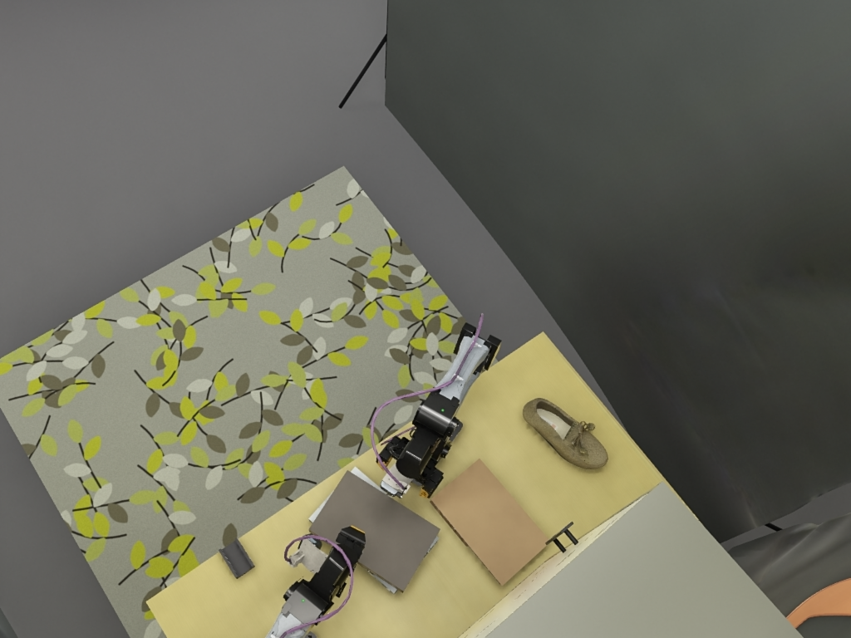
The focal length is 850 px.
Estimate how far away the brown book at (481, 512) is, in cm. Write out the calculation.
True size ≈ 26.3 cm
Edges: (453, 479), (525, 564)
Size in the image = √((525 − 453)² + (564 − 479)²) = 111 px
Distance from the camera = focal length × true size / size in the image = 850 × 26.3 / 111 = 201.4 cm
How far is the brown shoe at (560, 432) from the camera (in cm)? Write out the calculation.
True size ≈ 23.6 cm
Edges: (522, 413), (607, 456)
Size in the image = √((607 − 522)² + (456 − 413)²) = 95 px
Distance from the camera = focal length × true size / size in the image = 850 × 23.6 / 95 = 211.2 cm
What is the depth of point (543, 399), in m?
2.148
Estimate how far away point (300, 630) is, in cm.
161.4
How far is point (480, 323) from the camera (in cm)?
190.3
